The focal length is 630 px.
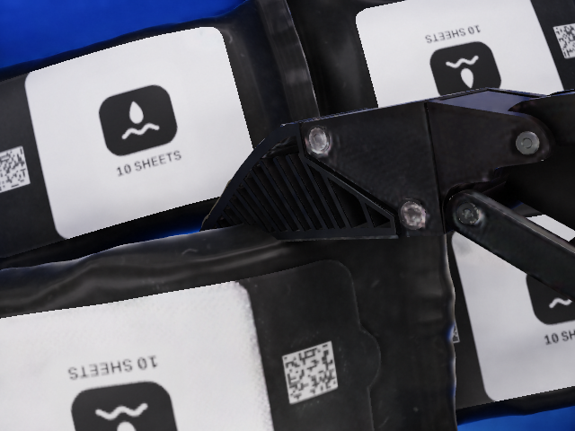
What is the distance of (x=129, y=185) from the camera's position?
0.619 feet

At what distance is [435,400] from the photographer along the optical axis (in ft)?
0.53

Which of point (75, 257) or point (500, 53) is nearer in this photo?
point (75, 257)

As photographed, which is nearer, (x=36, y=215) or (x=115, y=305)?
(x=115, y=305)

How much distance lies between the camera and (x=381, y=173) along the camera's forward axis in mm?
116

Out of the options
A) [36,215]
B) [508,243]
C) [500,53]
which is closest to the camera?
[508,243]

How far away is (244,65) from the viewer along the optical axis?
198 mm

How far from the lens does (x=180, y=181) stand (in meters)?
0.19

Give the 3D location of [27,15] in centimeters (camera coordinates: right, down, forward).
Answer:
(-8.4, -6.5, 20.4)

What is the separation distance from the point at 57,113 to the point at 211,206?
0.182 feet

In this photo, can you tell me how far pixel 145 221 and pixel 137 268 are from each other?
53 millimetres

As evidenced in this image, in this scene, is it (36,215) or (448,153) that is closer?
(448,153)

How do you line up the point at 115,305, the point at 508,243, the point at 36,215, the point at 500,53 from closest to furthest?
the point at 508,243
the point at 115,305
the point at 36,215
the point at 500,53

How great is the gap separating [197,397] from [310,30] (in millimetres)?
134

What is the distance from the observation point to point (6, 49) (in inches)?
8.54

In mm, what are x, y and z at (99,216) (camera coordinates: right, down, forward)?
(-56, 0, 188)

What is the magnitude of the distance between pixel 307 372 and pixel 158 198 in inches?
2.89

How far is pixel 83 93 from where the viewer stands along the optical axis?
0.635ft

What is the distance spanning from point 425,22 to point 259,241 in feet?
0.38

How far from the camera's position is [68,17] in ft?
0.69

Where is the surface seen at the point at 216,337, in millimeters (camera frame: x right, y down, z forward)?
(-16, 27, 139)

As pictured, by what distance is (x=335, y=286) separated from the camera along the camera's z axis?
0.14 metres
